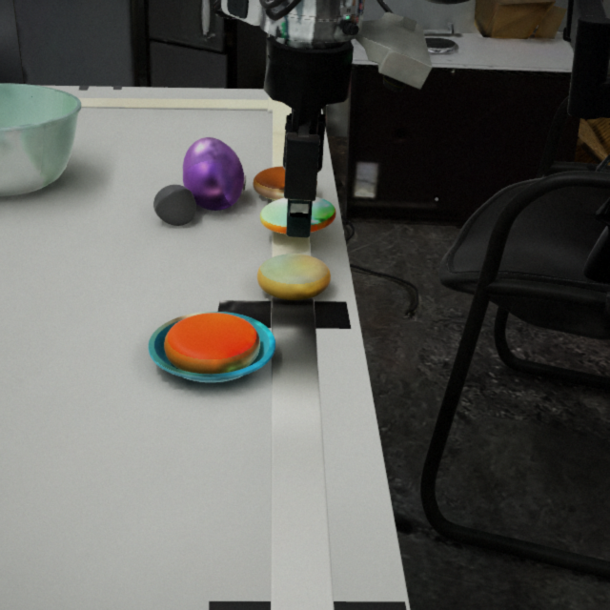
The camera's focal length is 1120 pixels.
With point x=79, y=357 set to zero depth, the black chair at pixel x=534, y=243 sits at 102.7 cm.
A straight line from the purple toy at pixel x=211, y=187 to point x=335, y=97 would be 17.4 cm long.
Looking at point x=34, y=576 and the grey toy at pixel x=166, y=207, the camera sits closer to point x=34, y=576.
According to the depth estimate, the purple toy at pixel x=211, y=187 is 107.0 cm from the camera.
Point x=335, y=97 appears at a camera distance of 95.9 cm.
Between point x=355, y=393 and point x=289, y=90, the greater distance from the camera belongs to point x=289, y=90.
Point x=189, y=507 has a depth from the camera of 68.2 cm.
